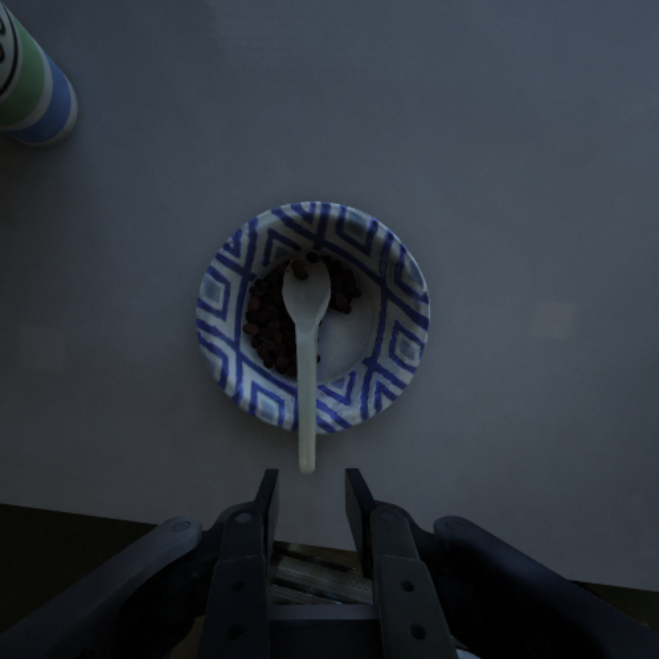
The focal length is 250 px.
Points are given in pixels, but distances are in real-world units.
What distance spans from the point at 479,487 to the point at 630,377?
0.153 meters

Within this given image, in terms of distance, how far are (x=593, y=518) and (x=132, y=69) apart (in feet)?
1.701

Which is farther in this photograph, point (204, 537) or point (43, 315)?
point (43, 315)

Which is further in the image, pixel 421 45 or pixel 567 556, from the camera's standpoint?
pixel 567 556

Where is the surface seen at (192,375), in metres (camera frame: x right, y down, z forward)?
(-0.117, 0.037, 0.188)

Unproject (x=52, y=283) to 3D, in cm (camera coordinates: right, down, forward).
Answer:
(-22.0, -3.6, 16.7)

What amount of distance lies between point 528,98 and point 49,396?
1.424 ft

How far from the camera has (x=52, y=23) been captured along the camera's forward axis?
0.499 feet

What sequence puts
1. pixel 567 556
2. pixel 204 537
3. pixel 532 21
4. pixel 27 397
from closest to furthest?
1. pixel 204 537
2. pixel 27 397
3. pixel 532 21
4. pixel 567 556

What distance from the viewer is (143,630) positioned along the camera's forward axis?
0.197ft

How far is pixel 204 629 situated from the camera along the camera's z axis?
4.0cm

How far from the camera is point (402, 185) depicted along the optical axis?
0.196m

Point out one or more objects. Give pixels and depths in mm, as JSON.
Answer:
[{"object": "patterned paper bowl", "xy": [400, 322], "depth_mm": 178}, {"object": "coffee beans", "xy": [266, 339], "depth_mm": 188}, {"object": "spoon", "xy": [302, 308], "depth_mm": 176}]

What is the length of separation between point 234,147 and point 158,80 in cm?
6.9

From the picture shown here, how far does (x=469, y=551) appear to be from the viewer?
0.233 ft

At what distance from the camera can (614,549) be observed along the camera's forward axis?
254 mm

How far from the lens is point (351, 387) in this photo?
0.186 meters

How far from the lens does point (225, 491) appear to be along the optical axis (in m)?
0.201
